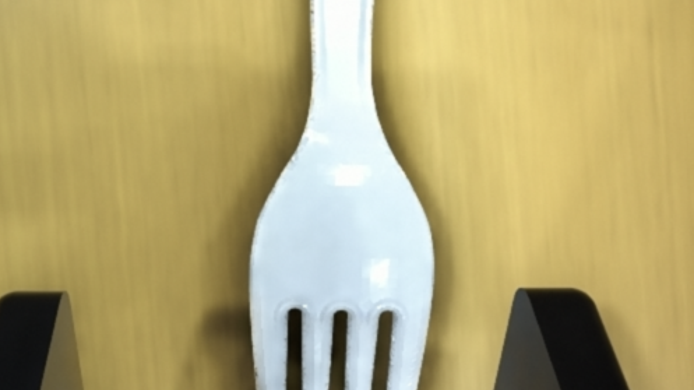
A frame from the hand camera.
Looking down the gripper's axis, the fingertips are behind the white fork by 0.02 metres.
Relative to my fingers, the spot at pixel <161, 2> is on my left.
To be level with the spot at pixel <161, 2>, the gripper must still advance 0.05 metres.
